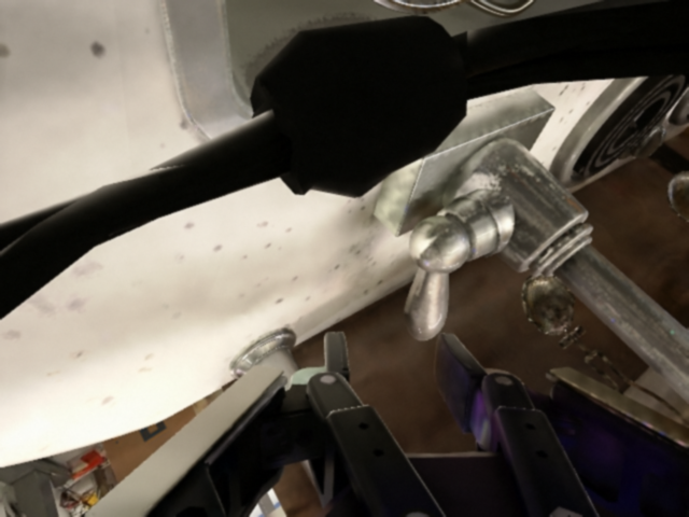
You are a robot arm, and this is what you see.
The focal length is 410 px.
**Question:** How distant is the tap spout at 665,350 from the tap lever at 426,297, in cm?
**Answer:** approximately 9.0 cm

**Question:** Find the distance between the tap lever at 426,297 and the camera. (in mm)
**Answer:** approximately 188 mm

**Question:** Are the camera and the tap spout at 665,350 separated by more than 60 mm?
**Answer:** yes

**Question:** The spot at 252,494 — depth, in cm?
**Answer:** approximately 10.5 cm

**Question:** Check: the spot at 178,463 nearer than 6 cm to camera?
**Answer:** no

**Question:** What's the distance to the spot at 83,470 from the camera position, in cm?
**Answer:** approximately 141.2 cm

